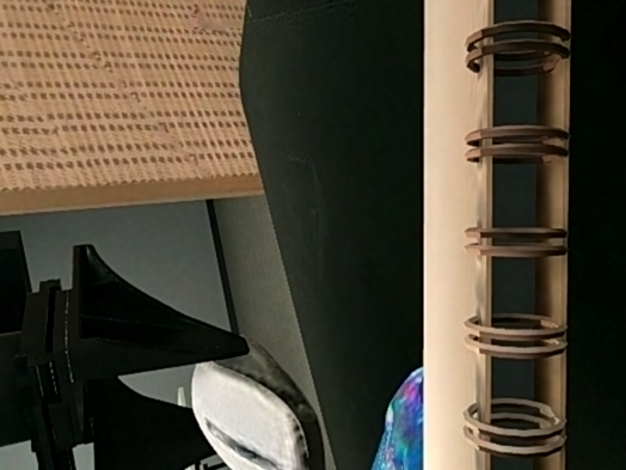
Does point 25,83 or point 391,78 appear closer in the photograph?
point 391,78

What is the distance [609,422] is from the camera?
0.220m

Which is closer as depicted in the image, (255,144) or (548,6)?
(548,6)

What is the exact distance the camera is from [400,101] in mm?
374

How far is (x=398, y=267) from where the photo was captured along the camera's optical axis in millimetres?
406

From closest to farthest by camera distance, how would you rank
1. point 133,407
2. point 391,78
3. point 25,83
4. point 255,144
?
point 133,407, point 391,78, point 255,144, point 25,83

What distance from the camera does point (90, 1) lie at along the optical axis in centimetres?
100.5

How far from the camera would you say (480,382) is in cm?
5.3

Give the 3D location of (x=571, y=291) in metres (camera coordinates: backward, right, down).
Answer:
(-0.234, 0.117, 0.025)

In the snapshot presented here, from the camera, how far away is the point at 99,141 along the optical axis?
922 mm

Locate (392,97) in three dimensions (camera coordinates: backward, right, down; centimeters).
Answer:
(-38.6, 5.8, -9.7)

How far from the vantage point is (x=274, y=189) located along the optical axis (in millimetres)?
745

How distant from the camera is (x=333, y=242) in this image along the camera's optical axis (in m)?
0.539

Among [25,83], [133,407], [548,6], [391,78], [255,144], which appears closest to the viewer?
[548,6]

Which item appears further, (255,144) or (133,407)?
(255,144)

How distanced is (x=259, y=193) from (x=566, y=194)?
0.918 meters

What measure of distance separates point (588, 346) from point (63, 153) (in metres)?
0.849

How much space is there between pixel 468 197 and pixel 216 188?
2.926ft

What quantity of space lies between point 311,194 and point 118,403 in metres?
0.302

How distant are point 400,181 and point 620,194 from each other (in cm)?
19.5

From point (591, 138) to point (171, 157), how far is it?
2.641 ft

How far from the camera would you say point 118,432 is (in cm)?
33.2

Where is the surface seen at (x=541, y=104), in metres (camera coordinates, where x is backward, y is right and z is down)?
(-0.057, 0.025, -0.014)
